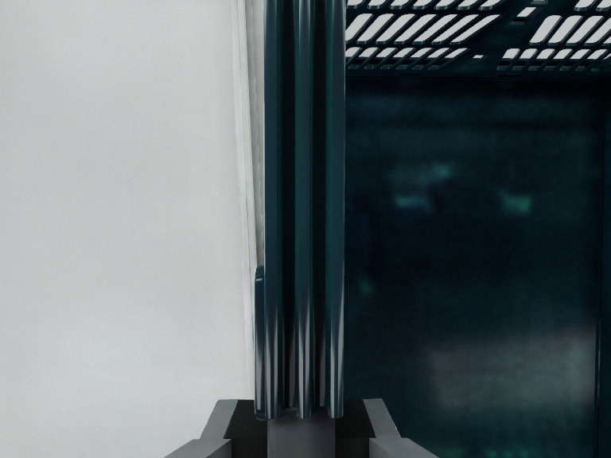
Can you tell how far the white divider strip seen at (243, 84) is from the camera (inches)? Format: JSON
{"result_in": 11.7}
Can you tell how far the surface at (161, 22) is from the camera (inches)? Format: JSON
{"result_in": 13.1}
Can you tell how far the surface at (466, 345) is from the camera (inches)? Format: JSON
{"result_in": 8.1}
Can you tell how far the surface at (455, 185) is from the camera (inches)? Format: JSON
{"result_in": 8.0}
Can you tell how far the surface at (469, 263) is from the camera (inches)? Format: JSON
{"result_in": 8.1}
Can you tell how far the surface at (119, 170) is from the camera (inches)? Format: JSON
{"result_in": 13.2}
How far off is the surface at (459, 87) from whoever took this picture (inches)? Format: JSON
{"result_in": 7.9}
